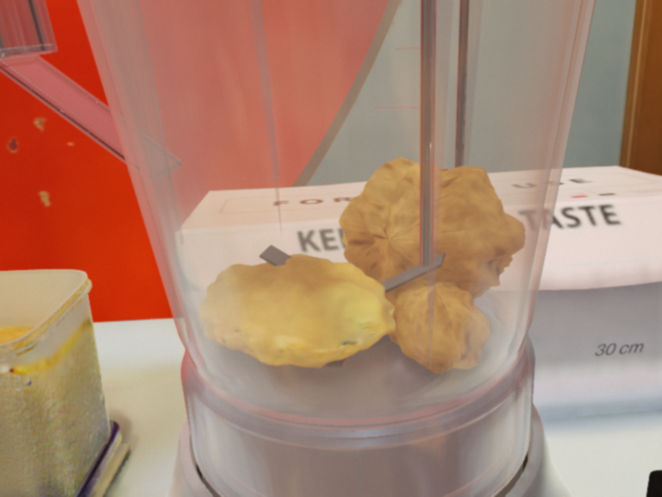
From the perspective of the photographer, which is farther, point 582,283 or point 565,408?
point 565,408

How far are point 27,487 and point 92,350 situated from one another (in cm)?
8.7

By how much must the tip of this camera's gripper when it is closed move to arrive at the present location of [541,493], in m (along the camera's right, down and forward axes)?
(0.048, 0.014, 0.045)

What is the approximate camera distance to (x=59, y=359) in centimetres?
35.1

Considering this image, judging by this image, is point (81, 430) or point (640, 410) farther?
point (640, 410)

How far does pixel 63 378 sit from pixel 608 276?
0.323 metres

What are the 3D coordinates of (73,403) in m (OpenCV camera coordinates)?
(-0.154, 0.093, 0.368)

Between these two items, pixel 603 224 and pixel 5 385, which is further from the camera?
pixel 603 224

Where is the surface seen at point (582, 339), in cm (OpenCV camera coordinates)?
(16.6, 6.0, 40.7)

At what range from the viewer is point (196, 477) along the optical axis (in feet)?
0.498

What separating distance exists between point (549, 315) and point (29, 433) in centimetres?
31.7

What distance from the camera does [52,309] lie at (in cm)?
41.0

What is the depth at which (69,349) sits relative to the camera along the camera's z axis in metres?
0.362

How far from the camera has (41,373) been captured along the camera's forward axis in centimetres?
33.2

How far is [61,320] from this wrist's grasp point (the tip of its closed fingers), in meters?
0.289

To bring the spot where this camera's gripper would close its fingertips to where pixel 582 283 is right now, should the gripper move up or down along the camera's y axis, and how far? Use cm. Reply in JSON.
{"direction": "up", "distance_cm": 2.4}

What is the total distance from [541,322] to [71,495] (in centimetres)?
31.1

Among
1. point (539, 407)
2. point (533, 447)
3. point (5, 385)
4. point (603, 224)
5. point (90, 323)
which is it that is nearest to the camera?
point (533, 447)

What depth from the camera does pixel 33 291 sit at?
40.7cm

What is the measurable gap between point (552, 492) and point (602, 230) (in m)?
0.248

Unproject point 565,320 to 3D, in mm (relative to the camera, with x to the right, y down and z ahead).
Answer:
(153, 47, 402)

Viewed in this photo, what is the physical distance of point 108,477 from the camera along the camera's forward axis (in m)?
0.389

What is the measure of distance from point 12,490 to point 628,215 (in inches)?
15.30

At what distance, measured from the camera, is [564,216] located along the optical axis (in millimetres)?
368

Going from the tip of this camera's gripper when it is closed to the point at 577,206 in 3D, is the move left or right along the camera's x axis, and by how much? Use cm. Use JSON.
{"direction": "right", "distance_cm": 14.5}

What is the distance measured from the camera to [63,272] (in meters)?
0.401

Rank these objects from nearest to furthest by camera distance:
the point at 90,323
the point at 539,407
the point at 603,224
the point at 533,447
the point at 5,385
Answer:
the point at 533,447, the point at 5,385, the point at 603,224, the point at 90,323, the point at 539,407
